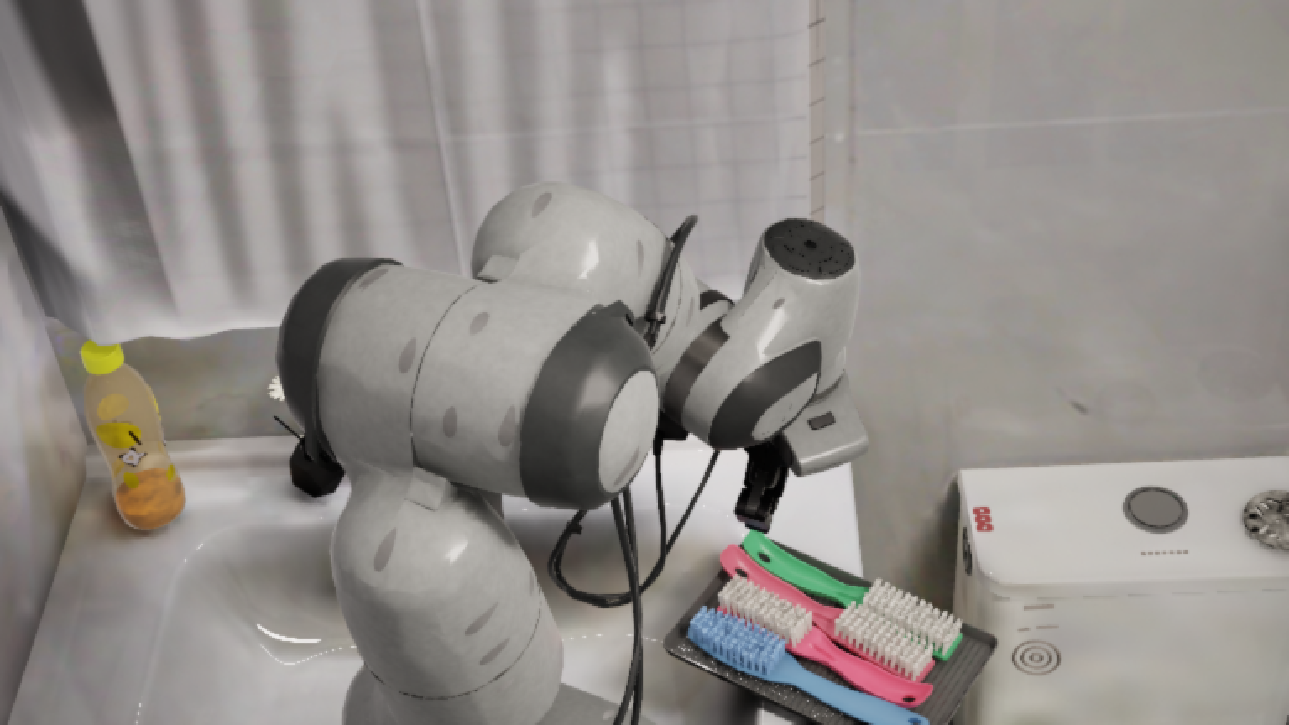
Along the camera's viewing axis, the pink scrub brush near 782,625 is 1.72 m out.
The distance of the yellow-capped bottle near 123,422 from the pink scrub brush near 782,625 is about 0.66 m.
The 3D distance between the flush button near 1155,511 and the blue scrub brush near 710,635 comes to 0.51 m.
